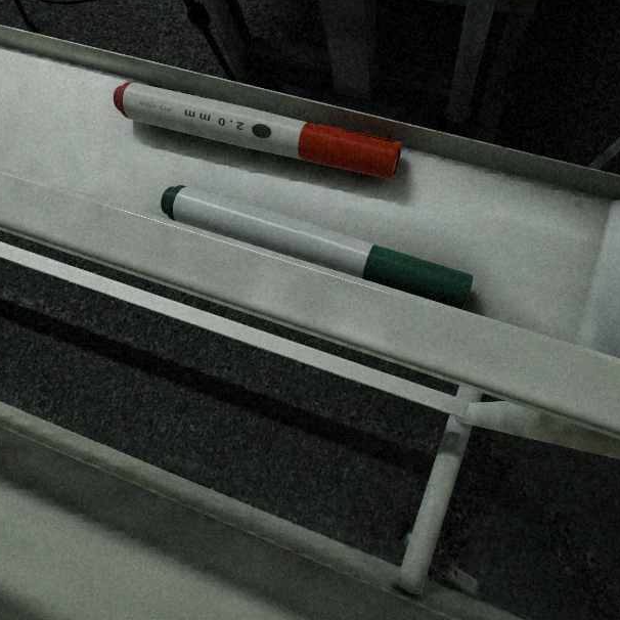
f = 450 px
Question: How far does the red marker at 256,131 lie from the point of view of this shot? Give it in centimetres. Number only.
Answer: 19.7

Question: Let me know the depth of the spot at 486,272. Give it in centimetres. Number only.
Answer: 18.2

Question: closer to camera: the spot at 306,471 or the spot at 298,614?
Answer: spot at 298,614

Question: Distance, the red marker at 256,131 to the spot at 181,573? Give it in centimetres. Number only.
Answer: 52.0

